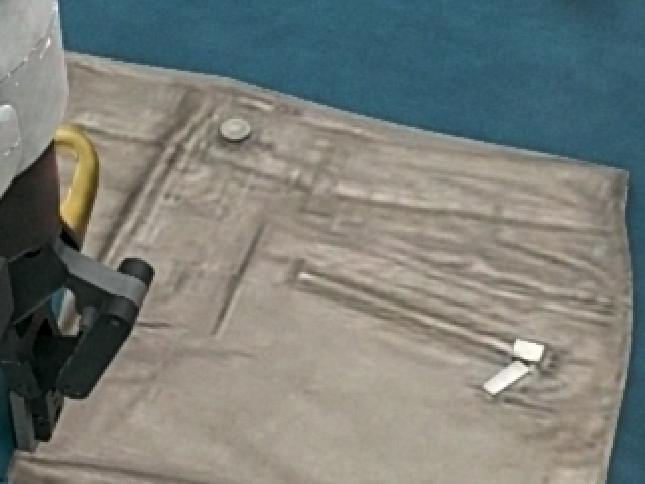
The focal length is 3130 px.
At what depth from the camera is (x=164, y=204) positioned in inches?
51.76

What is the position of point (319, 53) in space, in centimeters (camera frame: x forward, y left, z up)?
(139.6, 0.1, 8.4)

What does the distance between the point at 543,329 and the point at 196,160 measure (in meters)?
0.17

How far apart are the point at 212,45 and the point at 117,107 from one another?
6.4 centimetres

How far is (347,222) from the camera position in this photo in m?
1.31

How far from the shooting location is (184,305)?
50.05 inches

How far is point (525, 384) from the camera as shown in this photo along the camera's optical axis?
1245mm

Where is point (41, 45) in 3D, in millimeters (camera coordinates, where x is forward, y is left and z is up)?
(937, 84, 59)

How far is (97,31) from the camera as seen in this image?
4.607ft

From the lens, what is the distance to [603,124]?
136.6 centimetres

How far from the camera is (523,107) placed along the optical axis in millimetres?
1372

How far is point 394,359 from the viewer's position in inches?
49.32

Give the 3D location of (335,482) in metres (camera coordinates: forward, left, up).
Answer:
(1.203, -0.005, -0.093)

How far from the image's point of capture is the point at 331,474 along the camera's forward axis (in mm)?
1206
